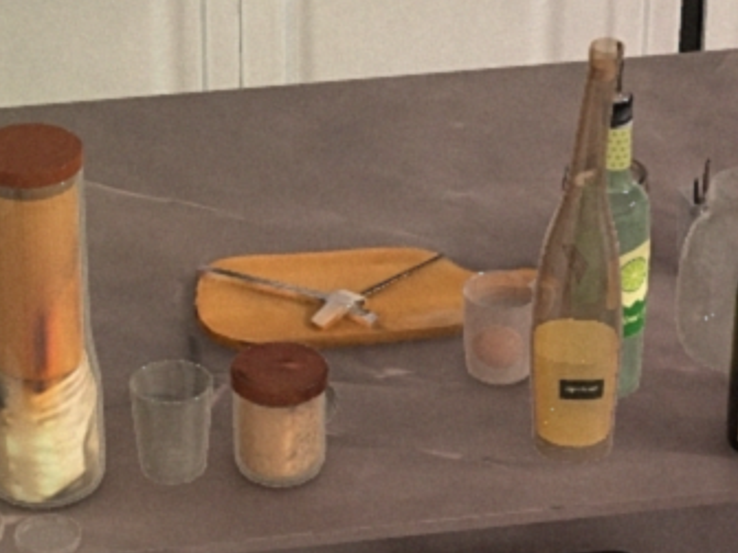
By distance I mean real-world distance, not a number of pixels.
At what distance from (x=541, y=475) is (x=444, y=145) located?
659mm

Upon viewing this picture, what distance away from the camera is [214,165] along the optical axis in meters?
3.52

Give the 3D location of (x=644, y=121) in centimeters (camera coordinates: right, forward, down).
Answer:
(30.8, 361.9, -17.3)

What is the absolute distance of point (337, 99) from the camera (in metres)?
3.66

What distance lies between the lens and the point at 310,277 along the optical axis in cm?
328.8

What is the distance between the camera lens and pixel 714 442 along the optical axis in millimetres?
3050

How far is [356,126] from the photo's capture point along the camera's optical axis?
3.60 metres

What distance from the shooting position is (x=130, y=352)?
318.3cm

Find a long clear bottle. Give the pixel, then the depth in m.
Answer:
(587,352), 2.947 m

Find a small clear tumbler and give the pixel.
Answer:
(165, 404)

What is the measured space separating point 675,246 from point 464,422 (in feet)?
1.35

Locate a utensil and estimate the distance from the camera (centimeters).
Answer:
(345, 306), 320.4 centimeters

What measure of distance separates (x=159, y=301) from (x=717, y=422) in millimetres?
587

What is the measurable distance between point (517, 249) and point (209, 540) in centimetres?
61.3

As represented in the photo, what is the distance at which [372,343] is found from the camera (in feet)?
10.50

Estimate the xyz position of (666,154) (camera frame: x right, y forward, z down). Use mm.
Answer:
(327, 3551, -134)

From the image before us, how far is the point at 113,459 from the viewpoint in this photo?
301.6 cm
